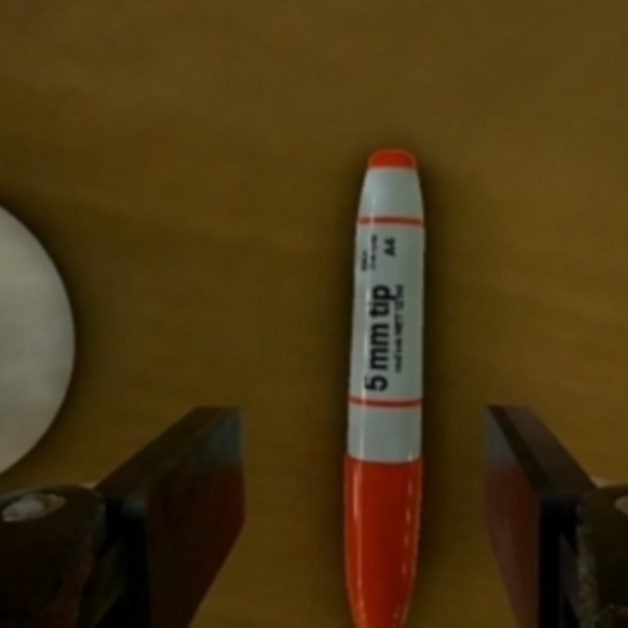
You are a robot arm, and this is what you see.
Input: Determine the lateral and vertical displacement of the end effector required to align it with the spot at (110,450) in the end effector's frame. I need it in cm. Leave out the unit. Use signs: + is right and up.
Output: [-8.2, -2.3]
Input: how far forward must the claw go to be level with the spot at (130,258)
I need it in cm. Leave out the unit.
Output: 7.0
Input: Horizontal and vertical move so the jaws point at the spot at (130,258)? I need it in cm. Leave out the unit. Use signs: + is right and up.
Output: [-7.4, +3.6]
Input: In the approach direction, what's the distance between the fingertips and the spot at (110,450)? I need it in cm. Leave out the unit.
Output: 6.7
